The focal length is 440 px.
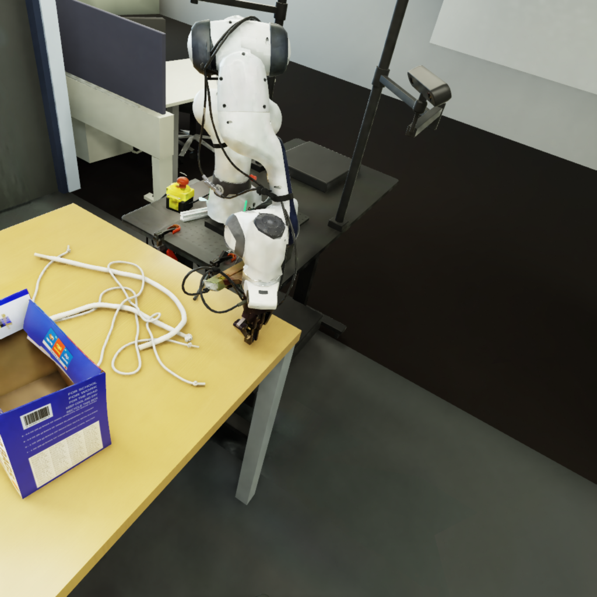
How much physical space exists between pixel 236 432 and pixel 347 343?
37.22 inches

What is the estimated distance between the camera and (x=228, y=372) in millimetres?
1083

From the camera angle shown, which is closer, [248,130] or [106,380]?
[248,130]

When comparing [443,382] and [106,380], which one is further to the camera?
[443,382]

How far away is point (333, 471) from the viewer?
2015 millimetres

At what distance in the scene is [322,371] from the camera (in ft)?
8.07

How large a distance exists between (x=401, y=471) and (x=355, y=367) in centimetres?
64.0

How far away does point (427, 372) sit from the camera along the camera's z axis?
2611 millimetres

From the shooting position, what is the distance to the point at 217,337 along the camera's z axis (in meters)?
1.16

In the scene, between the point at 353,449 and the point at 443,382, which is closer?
the point at 353,449

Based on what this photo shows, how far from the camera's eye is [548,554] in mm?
1912

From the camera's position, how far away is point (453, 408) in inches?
95.91

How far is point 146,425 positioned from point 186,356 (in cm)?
20.9

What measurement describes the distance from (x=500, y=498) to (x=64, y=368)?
80.12 inches

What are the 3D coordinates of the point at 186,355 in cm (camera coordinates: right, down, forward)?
(-27.8, 14.2, 109.7)

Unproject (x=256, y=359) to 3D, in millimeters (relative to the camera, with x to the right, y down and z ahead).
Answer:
(-108, 156, 1132)

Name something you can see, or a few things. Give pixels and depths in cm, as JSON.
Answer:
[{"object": "thin white rope", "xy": [129, 298], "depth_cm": 116.9}, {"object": "stop button", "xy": [182, 194], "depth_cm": 152.5}, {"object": "curved thick white rope", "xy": [160, 339], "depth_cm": 109.5}]

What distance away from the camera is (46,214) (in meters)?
1.43
